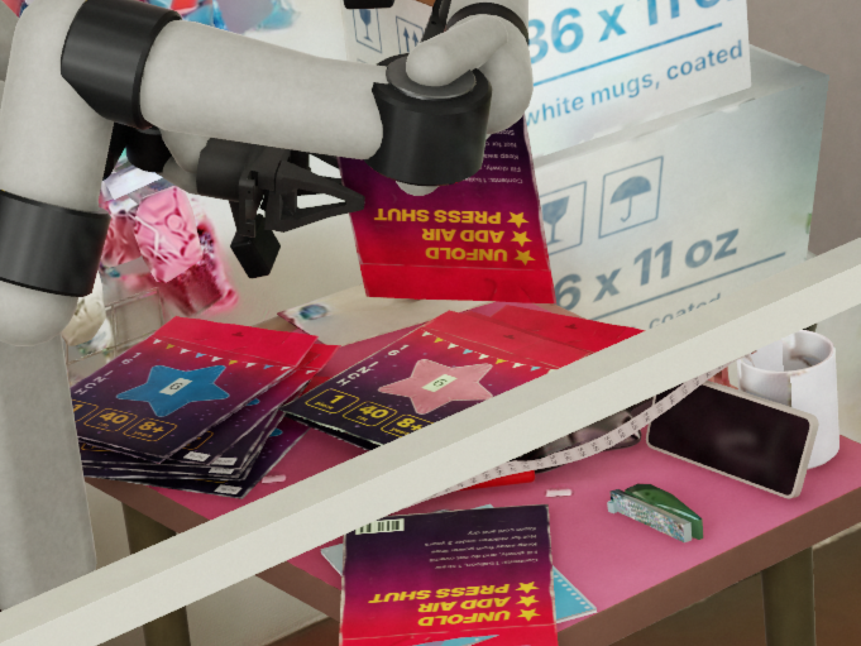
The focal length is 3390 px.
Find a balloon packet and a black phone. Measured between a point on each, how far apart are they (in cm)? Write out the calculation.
Balloon packet: at (507, 582), depth ≈ 275.1 cm
Black phone: at (697, 427), depth ≈ 289.3 cm
Difference in the image plane ≈ 21.2 cm
Depth difference = 289.3 - 275.1 = 14.2 cm
Straight-line distance = sqrt(difference in the image plane^2 + depth difference^2) = sqrt(21.2^2 + 14.2^2) = 25.5 cm
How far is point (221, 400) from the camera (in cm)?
306.6
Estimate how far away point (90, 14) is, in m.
2.395
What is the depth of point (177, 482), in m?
2.983
